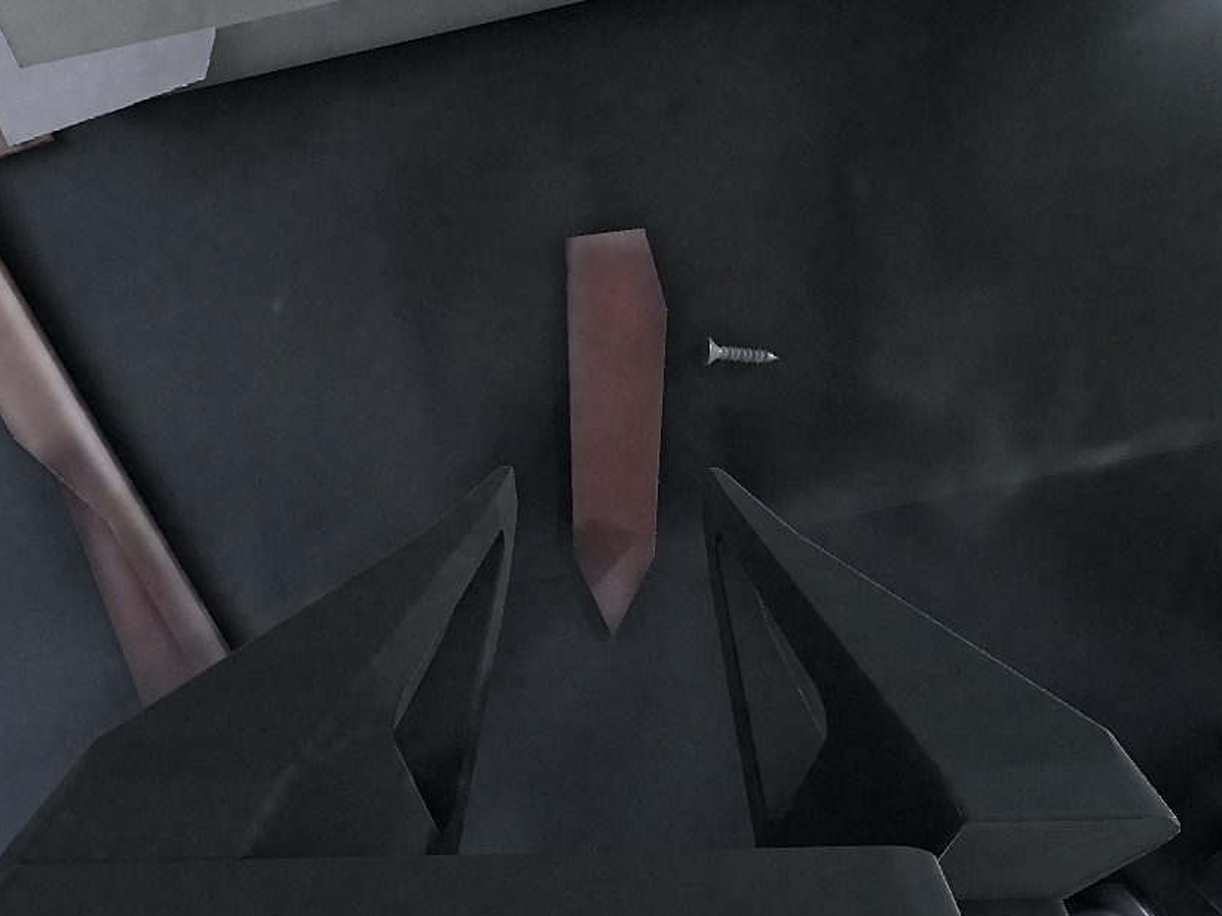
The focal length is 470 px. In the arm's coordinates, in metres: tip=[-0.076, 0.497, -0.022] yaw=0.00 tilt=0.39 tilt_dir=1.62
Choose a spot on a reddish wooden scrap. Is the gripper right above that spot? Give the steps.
Reddish wooden scrap: pixel (616, 266)
Spot straight below the gripper: (610, 470)
Error right in the image ~ 0.001 m
Error up in the image ~ 0.054 m
Image right, in the arm's axes = (cos(yaw), sin(yaw)) = (cos(0.00), sin(0.00)) = (1.000, 0.000)
Image up, in the arm's axes = (-sin(yaw), cos(yaw)) = (0.000, 1.000)
Move = error right * image right + error up * image up = 0.001 * (1.000, 0.000) + 0.054 * (0.000, 1.000) = (0.001, 0.054) m
Target = tip + move = (-0.076, 0.497) + (0.001, 0.054) = (-0.075, 0.551) m
Length of the move = sqrt(0.001**2 + 0.054**2) = 0.054 m
Lined up (within 0.02 m)? 0.054 >= 0.02, so no
